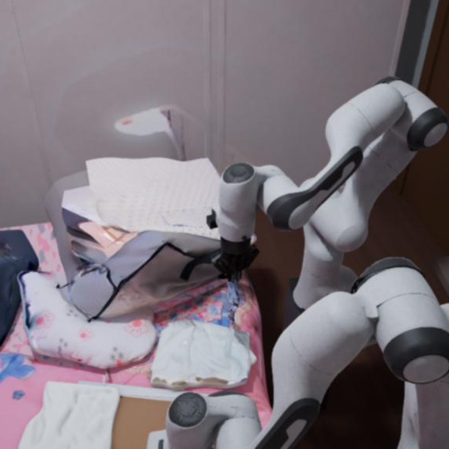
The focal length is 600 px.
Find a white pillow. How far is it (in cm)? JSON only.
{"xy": [106, 347], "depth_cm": 168.5}
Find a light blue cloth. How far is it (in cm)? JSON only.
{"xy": [231, 304], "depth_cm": 164.4}
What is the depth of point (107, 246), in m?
1.692
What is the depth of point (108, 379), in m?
1.673
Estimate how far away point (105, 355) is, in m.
1.673
